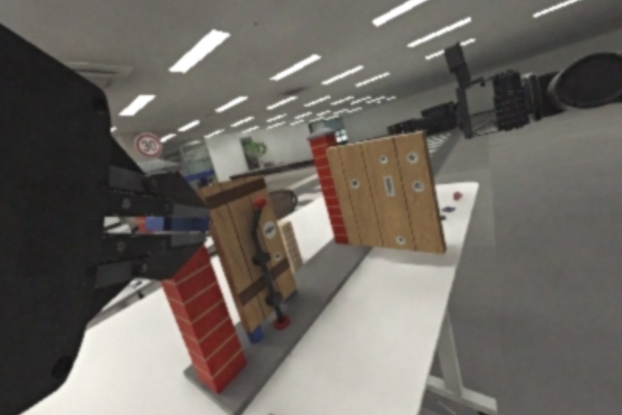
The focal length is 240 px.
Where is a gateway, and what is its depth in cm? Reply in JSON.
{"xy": [231, 367], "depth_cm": 27.1}
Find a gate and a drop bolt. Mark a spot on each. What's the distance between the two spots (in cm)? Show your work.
Gate: pixel (229, 195), depth ≈ 30.6 cm
Drop bolt: pixel (262, 202), depth ≈ 32.0 cm
Gap across the image ≈ 4.0 cm
Depth gap = 32.0 - 30.6 = 1.4 cm
Straight-line distance = √(gap across the image² + depth gap²) = √(4.0² + 1.4²) = 4.2 cm
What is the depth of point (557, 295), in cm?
122.0
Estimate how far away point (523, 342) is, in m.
1.040
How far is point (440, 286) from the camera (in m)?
0.342
